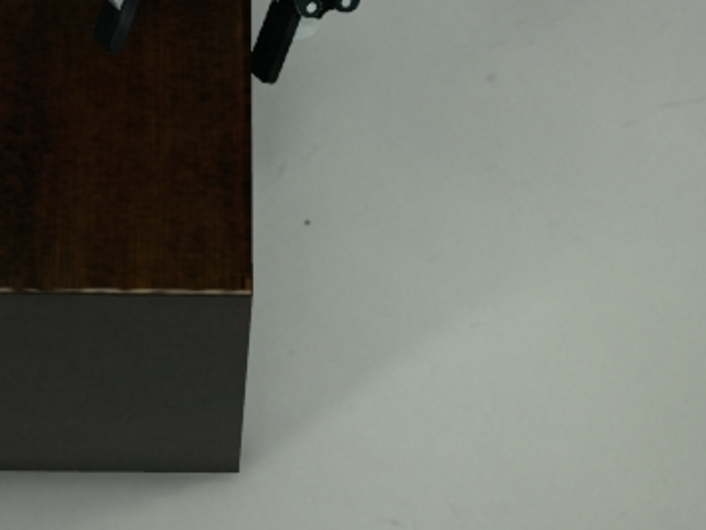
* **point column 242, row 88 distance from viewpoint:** 1.8 m.
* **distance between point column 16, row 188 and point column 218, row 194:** 0.1 m.
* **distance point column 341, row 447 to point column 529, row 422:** 0.1 m.
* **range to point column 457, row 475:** 1.9 m.
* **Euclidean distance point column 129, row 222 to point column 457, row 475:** 0.3 m.
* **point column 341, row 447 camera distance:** 1.9 m.
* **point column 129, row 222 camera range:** 1.7 m.
